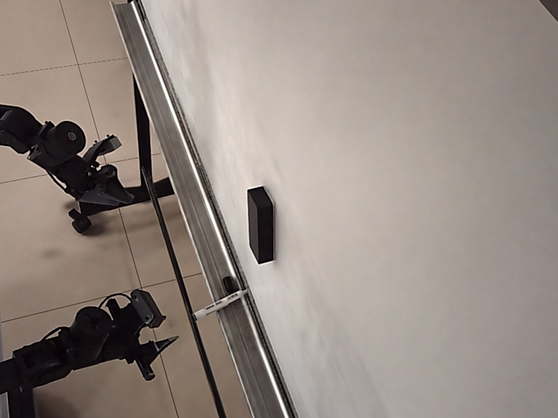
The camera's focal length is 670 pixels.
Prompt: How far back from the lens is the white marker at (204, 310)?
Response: 1316 millimeters

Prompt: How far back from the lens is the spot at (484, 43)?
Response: 435 millimeters

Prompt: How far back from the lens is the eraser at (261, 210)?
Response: 1004 millimeters

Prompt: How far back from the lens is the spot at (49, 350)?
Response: 1090 millimeters

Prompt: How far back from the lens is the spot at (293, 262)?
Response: 991 millimeters

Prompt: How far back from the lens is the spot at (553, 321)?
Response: 436 millimeters

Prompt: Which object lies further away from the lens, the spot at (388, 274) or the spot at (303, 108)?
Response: The spot at (303, 108)

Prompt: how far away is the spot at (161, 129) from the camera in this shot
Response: 1615 millimeters

